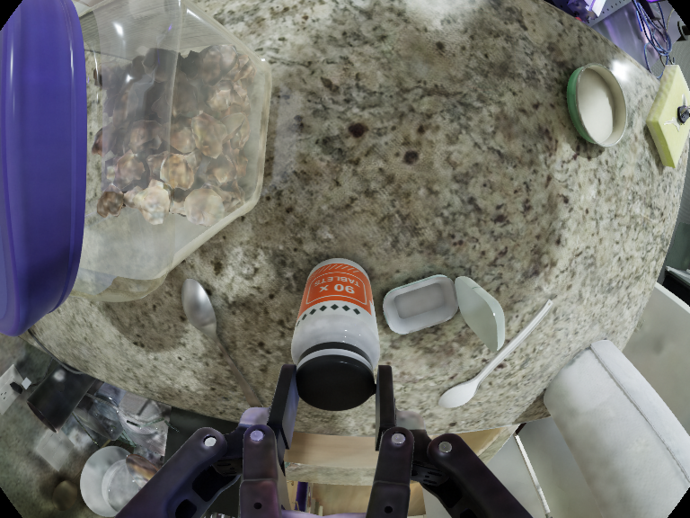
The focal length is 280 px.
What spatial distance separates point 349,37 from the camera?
0.153 meters

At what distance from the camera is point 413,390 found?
0.277m

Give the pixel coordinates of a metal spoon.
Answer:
(193,297)

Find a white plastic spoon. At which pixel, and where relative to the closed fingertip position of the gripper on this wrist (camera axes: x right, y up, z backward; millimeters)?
(456,394), offset (125, -86, -132)

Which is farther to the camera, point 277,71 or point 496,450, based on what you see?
point 496,450

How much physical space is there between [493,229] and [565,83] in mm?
147

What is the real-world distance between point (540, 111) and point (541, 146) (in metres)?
0.029

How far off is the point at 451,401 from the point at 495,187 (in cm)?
22.4

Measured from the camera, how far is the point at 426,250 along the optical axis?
214mm

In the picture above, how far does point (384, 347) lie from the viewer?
0.252 meters

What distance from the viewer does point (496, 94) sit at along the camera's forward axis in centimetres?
16.4

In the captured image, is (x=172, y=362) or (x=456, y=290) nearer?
(x=456, y=290)

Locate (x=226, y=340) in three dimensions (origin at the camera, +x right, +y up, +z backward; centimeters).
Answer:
(-11.5, -7.9, -25.3)

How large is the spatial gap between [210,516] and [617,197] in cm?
65.0

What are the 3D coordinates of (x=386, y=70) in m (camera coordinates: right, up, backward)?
(0.028, 0.127, -0.162)

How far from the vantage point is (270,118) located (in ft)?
0.579

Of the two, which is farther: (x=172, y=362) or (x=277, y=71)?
(x=172, y=362)

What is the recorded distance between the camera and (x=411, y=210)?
202 mm

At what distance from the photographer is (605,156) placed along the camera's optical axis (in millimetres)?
173
